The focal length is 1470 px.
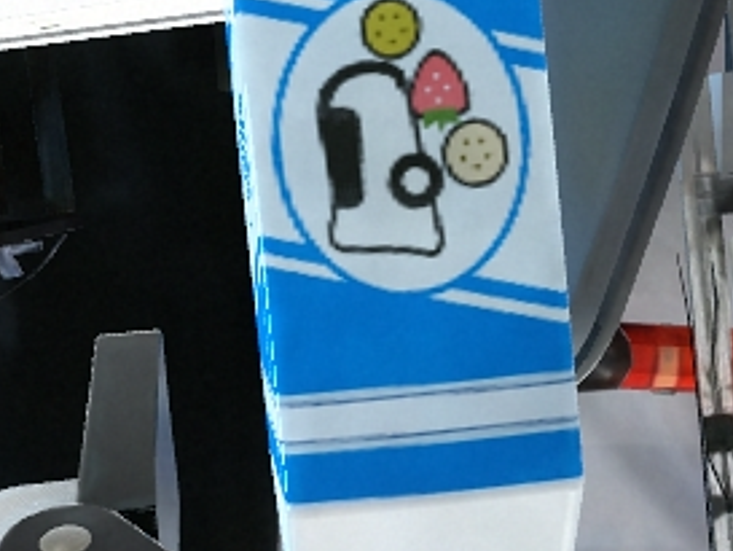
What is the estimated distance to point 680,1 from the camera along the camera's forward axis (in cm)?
79.0

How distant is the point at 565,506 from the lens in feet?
0.63

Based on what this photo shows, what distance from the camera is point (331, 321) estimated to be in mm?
184

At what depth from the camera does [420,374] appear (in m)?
0.19

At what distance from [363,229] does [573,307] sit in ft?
2.10

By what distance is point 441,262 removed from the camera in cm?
18.5

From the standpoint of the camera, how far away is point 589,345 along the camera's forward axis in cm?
81.9

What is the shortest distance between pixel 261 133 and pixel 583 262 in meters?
0.64

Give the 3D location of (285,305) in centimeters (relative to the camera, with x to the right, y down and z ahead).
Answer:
(-1.0, 0.4, 18.4)

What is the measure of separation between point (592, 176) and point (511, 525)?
0.65 meters

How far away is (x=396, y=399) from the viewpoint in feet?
0.61

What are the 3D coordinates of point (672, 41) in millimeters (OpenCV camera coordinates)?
(160, -123, 794)

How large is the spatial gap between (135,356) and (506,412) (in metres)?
0.06

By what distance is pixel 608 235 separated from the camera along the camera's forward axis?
31.84 inches

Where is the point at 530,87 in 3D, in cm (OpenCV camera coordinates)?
(2.0, -2.3, 18.5)

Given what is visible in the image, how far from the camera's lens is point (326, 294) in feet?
0.60
